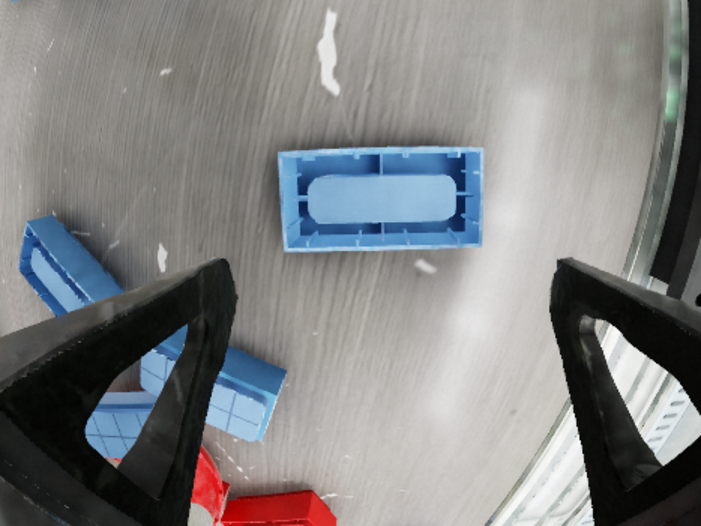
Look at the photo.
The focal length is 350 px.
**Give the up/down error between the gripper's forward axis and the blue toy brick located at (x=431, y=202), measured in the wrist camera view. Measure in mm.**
up: 11

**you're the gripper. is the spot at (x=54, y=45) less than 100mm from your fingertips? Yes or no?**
no

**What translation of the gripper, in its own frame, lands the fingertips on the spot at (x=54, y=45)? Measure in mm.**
left: 182, then up: 89, then forward: 76

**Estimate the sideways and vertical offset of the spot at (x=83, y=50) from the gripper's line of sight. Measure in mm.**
left: 154, then up: 79

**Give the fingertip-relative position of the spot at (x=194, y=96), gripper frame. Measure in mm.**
left: 80, then up: 44, then forward: 61

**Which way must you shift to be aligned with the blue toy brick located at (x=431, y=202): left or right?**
right

